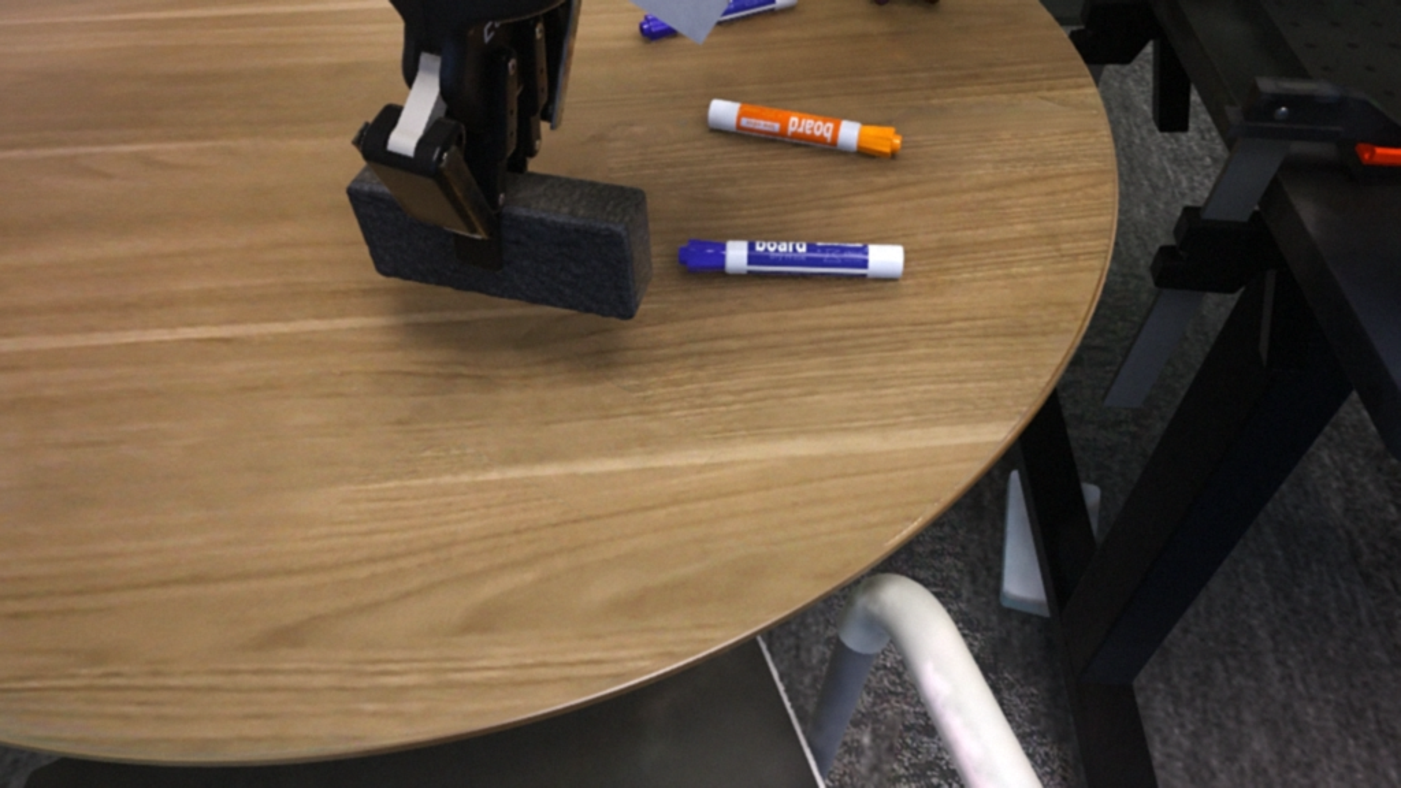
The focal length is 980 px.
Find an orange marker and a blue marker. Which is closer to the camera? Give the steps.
Orange marker: pixel (775, 123), depth ≈ 60.8 cm
Blue marker: pixel (831, 259), depth ≈ 52.5 cm
Depths: 52.5 < 60.8
Answer: blue marker
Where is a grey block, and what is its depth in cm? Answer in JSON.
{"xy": [558, 263], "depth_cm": 40.9}
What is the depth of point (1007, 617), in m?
1.195
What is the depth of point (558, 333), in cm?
51.2
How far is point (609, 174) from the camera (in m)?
0.599
